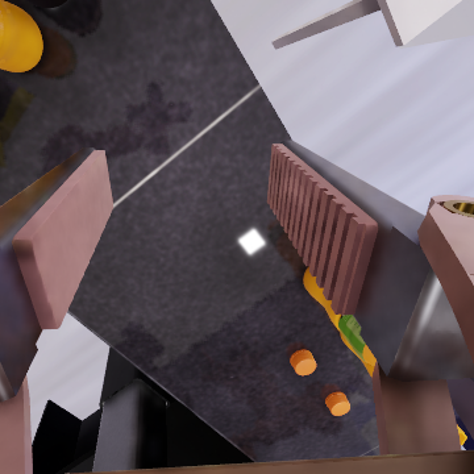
Question: How should I move — left/right, up/down — so the gripper aims at pixel (238, 192) (mm)? Reply in plain English.
Answer: Move 58 millimetres right and 93 millimetres down to align with pixel (238, 192).

Question: left or right of the jaws: pixel (62, 119)
Reply in plain English.
Answer: Left for pixel (62, 119).

Question: Report fingertip-to-pixel (233, 257) range. (in mm) Reply in plain English.
Answer: The gap is 280 millimetres.

Question: How far forward must the end effector still travel before its fingertips draw even with pixel (62, 119) (mm)? Reply in plain English.
Answer: Pixel (62, 119) is 217 millimetres ahead.

